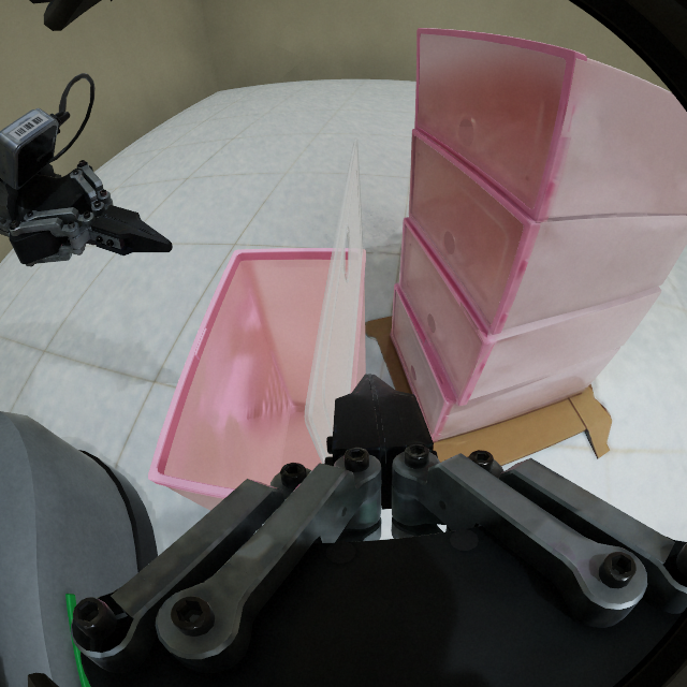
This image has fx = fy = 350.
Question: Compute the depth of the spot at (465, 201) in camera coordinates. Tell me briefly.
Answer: Maybe 0.272m.

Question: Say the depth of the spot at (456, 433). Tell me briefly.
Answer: It's 0.466m away.

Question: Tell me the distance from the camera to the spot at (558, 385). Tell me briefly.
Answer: Close to 0.442m.

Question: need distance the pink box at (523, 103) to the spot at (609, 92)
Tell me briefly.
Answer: It comes to 0.058m.

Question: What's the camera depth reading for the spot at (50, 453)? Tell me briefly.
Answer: Its depth is about 0.249m.

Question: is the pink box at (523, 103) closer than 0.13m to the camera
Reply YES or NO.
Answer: NO

